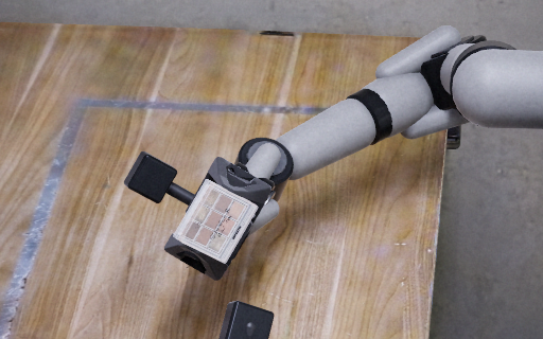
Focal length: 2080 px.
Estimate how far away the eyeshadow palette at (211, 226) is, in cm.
208.0
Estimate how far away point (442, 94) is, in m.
2.429
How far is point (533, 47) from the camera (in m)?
2.891
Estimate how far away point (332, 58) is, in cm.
285.5
